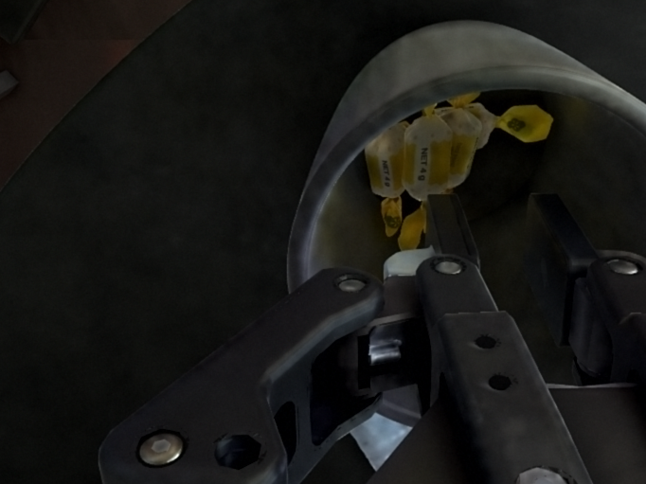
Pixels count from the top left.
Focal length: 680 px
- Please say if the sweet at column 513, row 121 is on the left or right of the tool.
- right
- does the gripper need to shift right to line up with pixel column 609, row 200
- yes
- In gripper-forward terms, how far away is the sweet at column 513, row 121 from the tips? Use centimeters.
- approx. 5.6cm
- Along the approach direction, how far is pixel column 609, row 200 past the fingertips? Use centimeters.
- approx. 1.5cm
